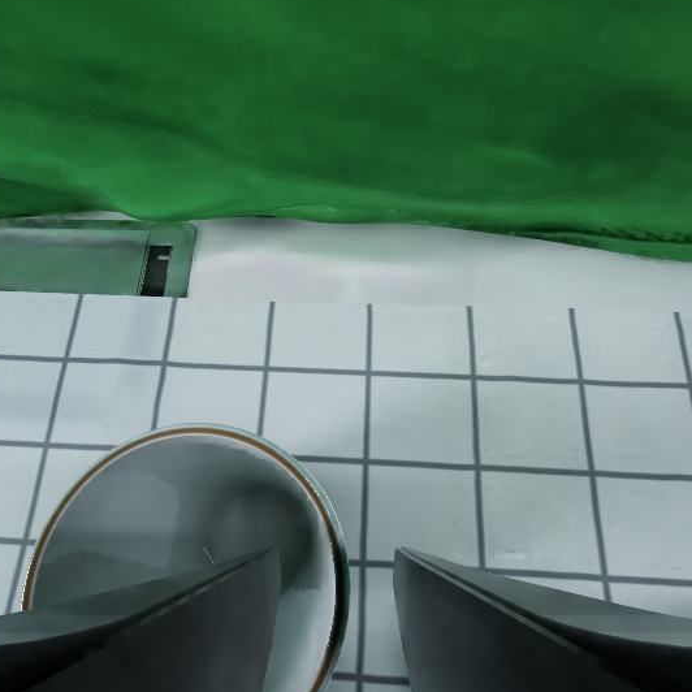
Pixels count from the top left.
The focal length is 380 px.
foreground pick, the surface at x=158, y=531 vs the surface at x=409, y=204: The surface at x=158, y=531
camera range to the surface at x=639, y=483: 15.5 cm
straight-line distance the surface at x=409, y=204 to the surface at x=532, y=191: 5.0 cm
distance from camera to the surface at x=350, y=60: 13.8 cm
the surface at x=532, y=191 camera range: 15.1 cm
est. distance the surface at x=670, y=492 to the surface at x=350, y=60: 20.6 cm
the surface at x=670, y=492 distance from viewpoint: 15.4 cm
